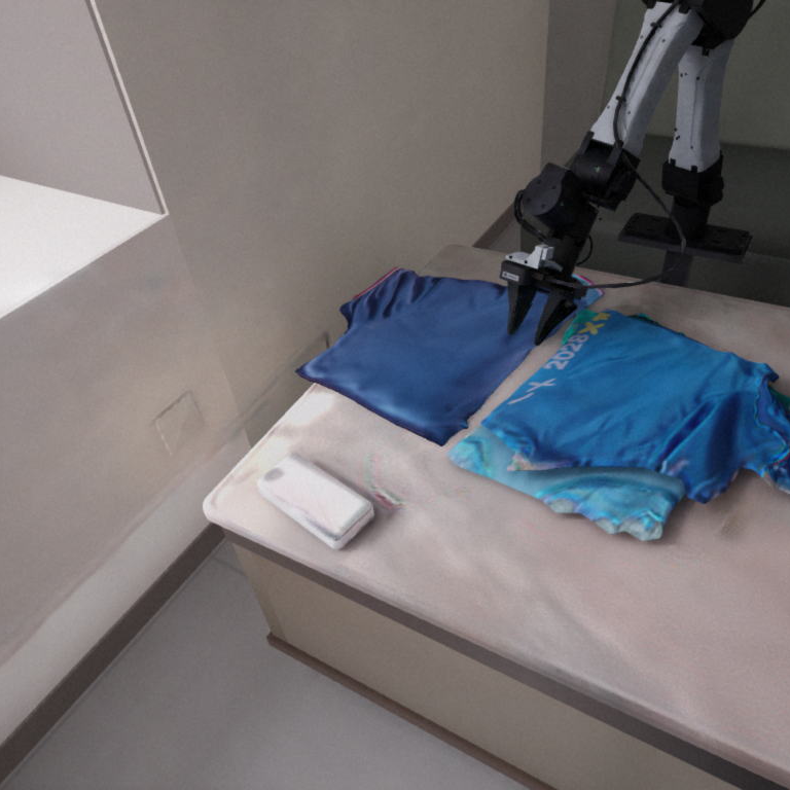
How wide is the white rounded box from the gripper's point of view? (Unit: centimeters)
6.9cm
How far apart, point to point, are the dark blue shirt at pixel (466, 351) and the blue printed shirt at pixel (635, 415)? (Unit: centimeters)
27.5cm
